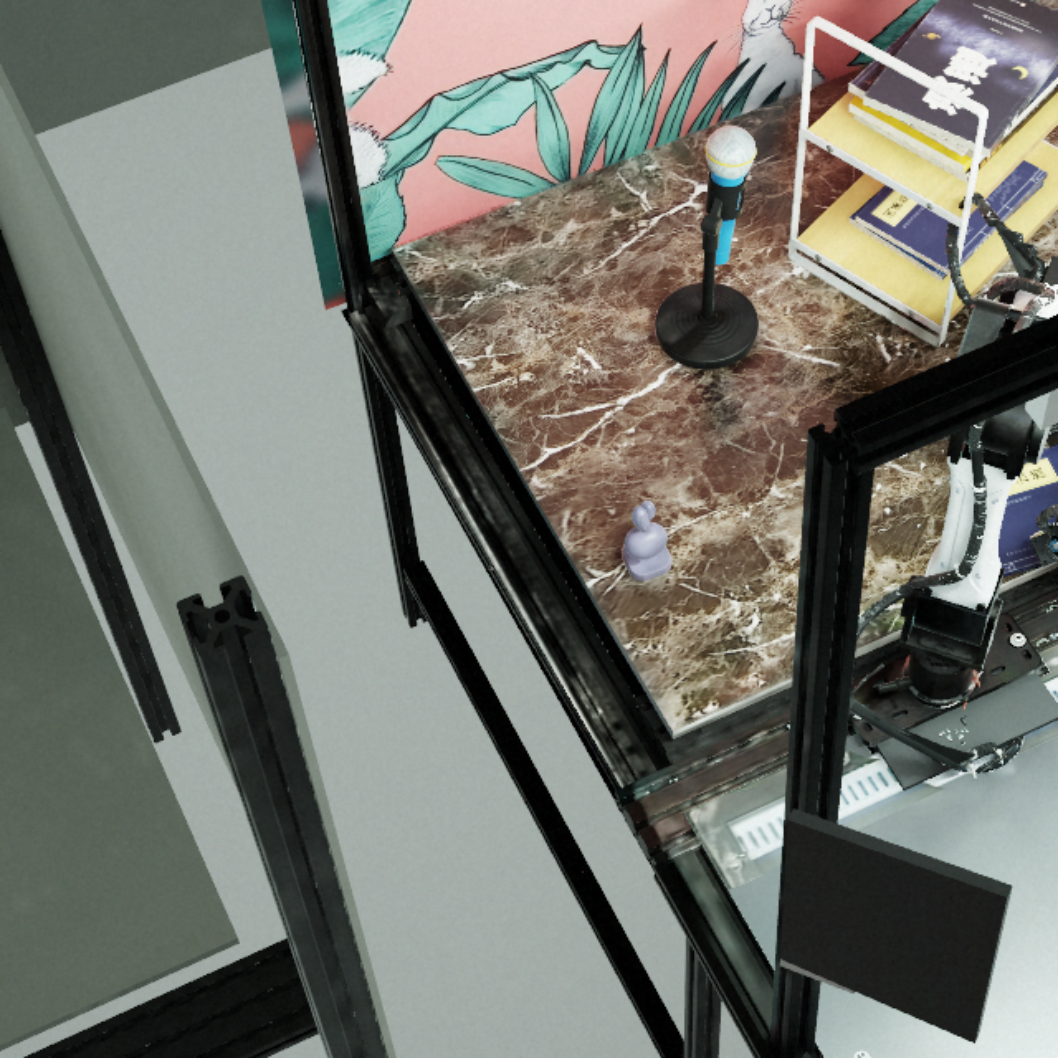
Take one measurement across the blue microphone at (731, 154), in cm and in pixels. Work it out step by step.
Actual size ≈ 6.4 cm
Edges: (731, 125), (731, 186)
Apparent size = 186 - 125 = 61 px
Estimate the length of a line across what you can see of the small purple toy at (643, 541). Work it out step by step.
Actual size ≈ 4.5 cm
Edges: (623, 548), (665, 534)
Apparent size = √((665 - 623)² + (548 - 534)²) = 44 px
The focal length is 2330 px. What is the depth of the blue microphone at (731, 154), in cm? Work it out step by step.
Distance = focal length · actual size / apparent size = 2330 · 6.4 / 61 = 244.5 cm
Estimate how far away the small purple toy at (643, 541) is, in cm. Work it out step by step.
Distance = focal length · actual size / apparent size = 2330 · 4.5 / 44 = 238.3 cm
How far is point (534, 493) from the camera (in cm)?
246.2
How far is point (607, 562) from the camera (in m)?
2.408
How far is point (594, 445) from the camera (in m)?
2.491
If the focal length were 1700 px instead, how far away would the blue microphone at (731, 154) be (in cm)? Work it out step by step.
Distance = focal length · actual size / apparent size = 1700 · 6.4 / 61 = 178.4 cm
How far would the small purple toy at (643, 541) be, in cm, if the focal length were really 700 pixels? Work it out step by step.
Distance = focal length · actual size / apparent size = 700 · 4.5 / 44 = 71.6 cm
